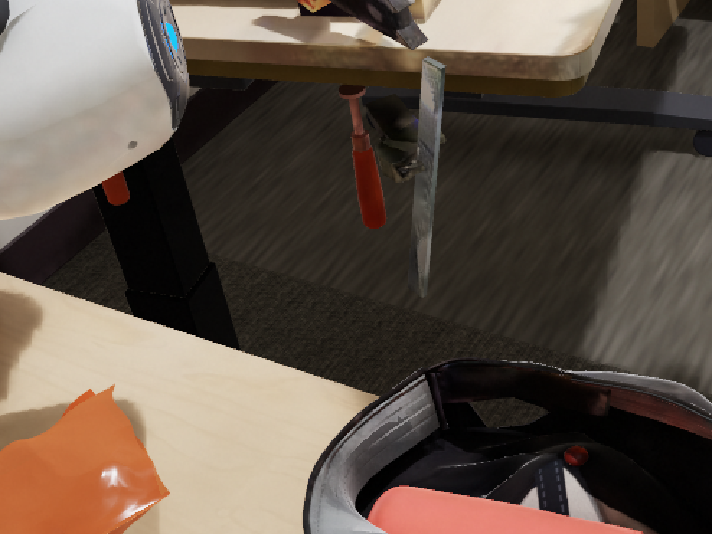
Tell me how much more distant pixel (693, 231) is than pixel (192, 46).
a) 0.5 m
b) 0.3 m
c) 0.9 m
c
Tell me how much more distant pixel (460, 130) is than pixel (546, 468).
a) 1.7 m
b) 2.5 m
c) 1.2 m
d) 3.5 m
a
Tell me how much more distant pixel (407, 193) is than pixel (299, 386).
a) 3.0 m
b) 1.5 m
b
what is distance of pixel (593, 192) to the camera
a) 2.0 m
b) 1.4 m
a
